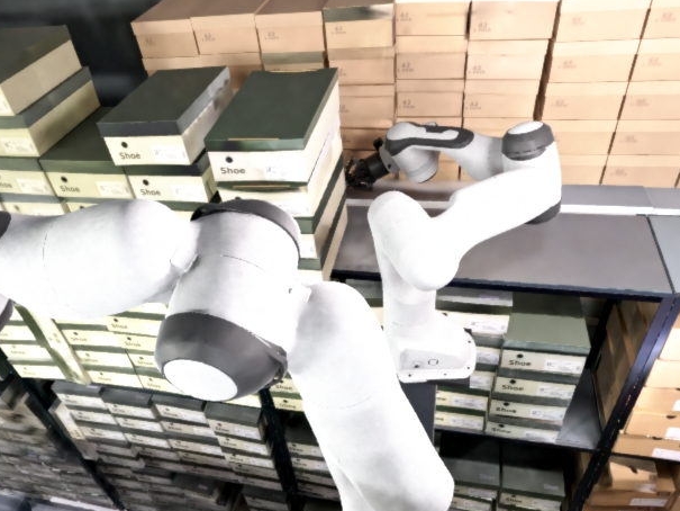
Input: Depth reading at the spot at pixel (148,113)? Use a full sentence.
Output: The spot at pixel (148,113) sits 1.32 metres from the camera.
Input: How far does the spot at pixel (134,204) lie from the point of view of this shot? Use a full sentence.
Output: Relative to the camera, the spot at pixel (134,204) sits at a depth of 0.48 metres.
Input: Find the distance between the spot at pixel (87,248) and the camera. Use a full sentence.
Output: The spot at pixel (87,248) appears at a camera distance of 0.47 metres.
